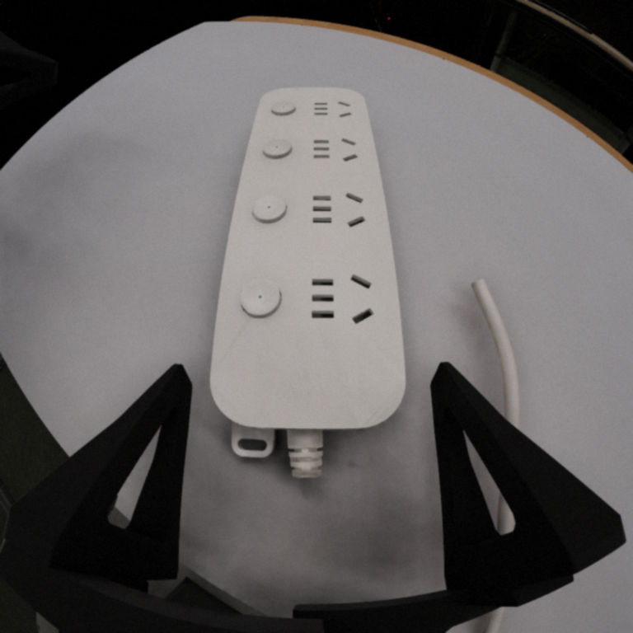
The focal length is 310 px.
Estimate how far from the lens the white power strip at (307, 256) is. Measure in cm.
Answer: About 11.8 cm.
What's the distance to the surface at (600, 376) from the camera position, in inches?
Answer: About 5.1 in.
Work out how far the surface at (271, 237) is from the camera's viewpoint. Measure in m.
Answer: About 0.121 m.
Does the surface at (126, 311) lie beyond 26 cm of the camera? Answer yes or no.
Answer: No.
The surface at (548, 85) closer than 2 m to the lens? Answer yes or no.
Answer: Yes.
